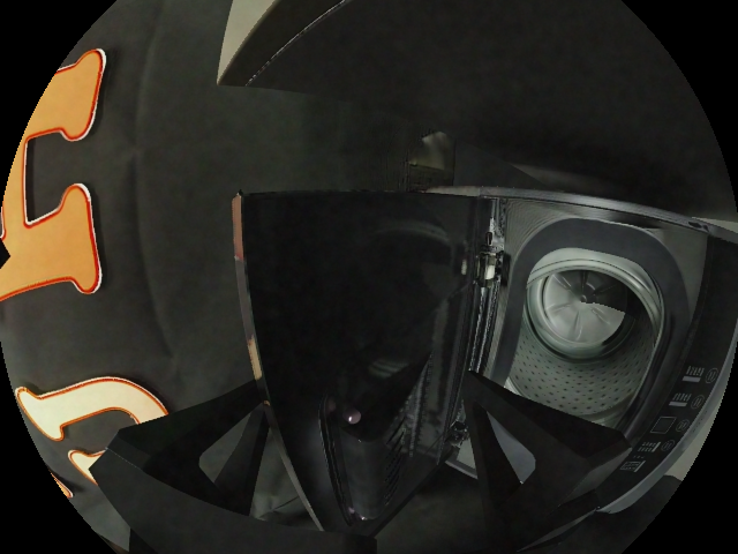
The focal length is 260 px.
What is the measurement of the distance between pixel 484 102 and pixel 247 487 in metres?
0.22

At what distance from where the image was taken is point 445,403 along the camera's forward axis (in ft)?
0.97

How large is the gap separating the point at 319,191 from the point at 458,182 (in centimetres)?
99.3

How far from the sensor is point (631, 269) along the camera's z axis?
0.20 meters

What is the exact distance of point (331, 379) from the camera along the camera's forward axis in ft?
0.41

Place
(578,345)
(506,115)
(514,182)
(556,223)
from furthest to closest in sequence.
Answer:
(514,182) → (578,345) → (556,223) → (506,115)

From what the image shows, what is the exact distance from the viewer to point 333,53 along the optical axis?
0.236 feet

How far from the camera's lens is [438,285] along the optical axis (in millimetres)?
200

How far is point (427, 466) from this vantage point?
31.3 cm

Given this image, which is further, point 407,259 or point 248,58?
point 407,259

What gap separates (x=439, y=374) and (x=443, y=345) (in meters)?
0.04

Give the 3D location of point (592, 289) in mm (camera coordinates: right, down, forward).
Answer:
(555, 30, 472)

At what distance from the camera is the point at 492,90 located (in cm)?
9.1

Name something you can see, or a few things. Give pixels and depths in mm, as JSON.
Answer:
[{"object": "dark washing machine lid", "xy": [390, 364], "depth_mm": 163}]

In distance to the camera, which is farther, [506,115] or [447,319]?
[447,319]

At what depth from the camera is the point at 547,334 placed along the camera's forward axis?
57.5 centimetres

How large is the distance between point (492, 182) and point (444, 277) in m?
0.82

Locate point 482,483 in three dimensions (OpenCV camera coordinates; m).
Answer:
(0.045, 0.081, 0.072)
